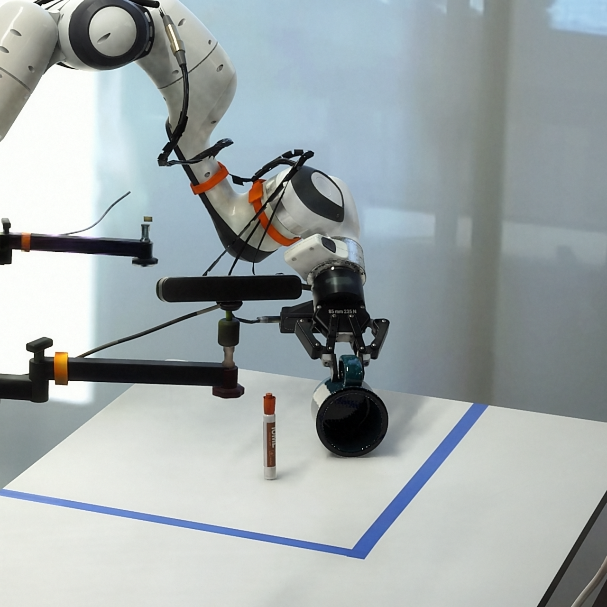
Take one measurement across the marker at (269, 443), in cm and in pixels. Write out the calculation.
Real size ≈ 9.2 cm
Opposite edges: (269, 415), (269, 479)
Apparent size = 479 - 415 = 64 px
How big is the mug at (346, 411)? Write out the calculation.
Real size ≈ 12.7 cm
Opposite edges: (327, 377), (369, 452)
Apparent size = √((369 - 327)² + (452 - 377)²) = 86 px
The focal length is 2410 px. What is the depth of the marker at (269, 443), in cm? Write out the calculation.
Distance = focal length × real size / apparent size = 2410 × 9.2 / 64 = 346.4 cm
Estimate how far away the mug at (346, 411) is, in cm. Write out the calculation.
Distance = focal length × real size / apparent size = 2410 × 12.7 / 86 = 355.9 cm
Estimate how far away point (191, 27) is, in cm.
341.6
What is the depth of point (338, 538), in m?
3.130
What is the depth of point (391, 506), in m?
3.243
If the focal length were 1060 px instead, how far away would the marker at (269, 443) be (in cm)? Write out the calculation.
Distance = focal length × real size / apparent size = 1060 × 9.2 / 64 = 152.4 cm
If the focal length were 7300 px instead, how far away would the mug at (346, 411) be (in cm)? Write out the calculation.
Distance = focal length × real size / apparent size = 7300 × 12.7 / 86 = 1078.0 cm
